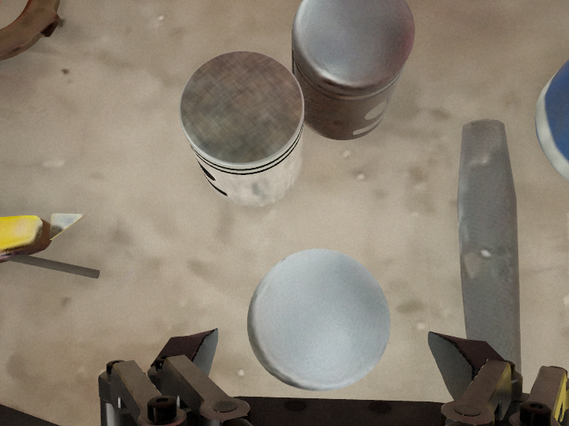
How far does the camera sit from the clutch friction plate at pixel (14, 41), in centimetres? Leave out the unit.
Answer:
33.3
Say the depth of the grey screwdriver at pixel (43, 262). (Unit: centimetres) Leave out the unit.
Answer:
29.4
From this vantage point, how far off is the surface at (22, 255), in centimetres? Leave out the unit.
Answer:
29.5
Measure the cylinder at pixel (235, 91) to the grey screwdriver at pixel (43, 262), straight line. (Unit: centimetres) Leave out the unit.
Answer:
14.0
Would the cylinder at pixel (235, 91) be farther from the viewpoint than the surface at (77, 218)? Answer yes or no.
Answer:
No
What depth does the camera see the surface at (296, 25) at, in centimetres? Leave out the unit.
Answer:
26.6
